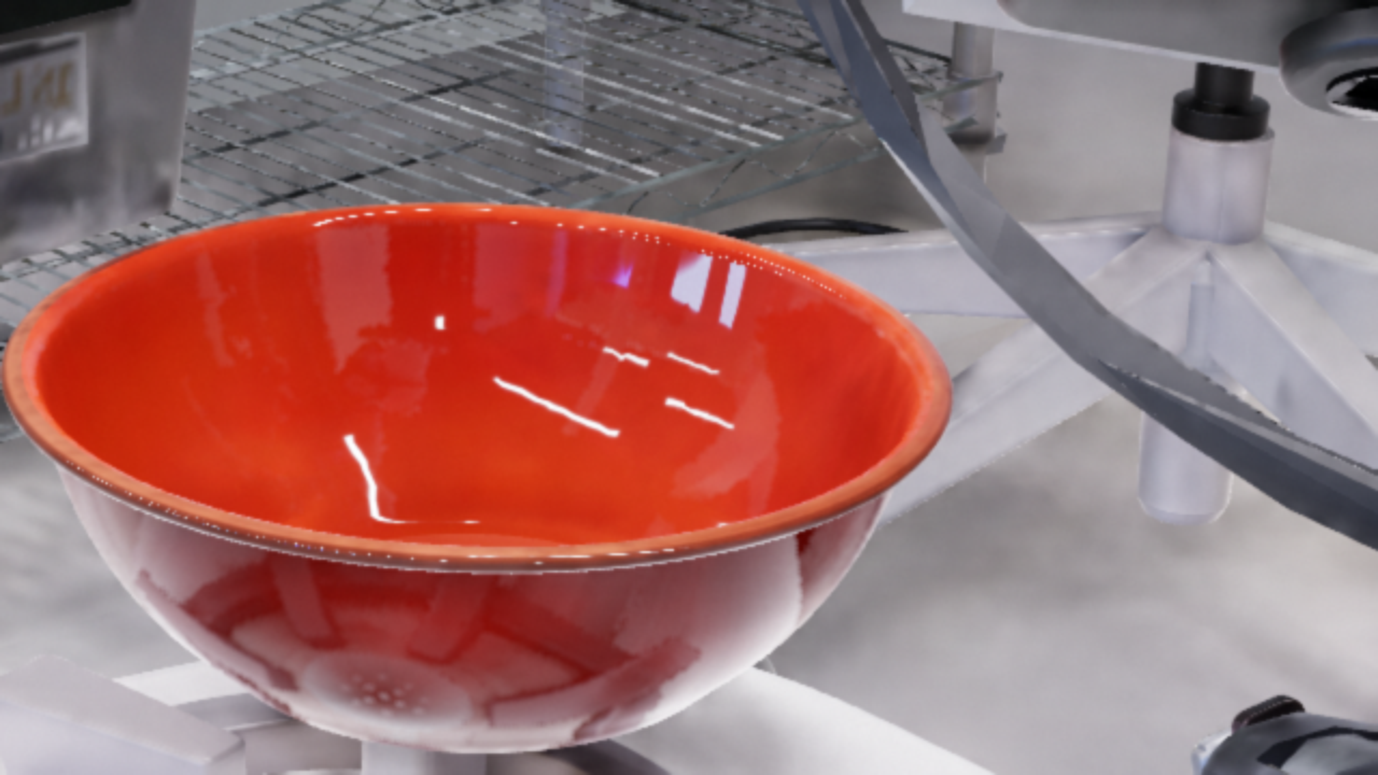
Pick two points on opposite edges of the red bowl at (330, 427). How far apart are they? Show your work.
Real span ~ 13.1 cm
Opposite edges: (62, 477), (903, 477)
Span in the image = 903 - 62 = 841 px
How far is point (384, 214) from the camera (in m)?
0.655
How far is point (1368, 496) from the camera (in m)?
0.276
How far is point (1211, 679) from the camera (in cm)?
164.6
